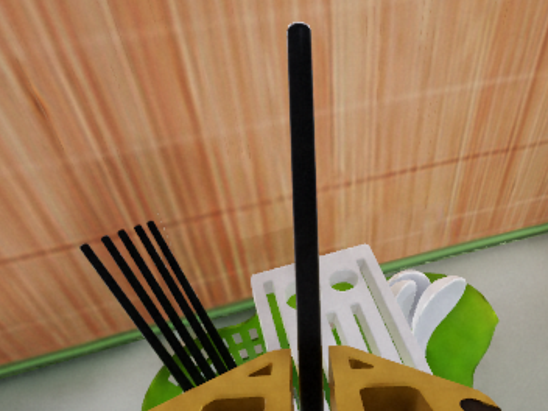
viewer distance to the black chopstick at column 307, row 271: 0.077 m.
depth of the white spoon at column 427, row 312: 0.271 m.
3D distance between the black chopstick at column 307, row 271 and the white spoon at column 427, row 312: 0.234 m.
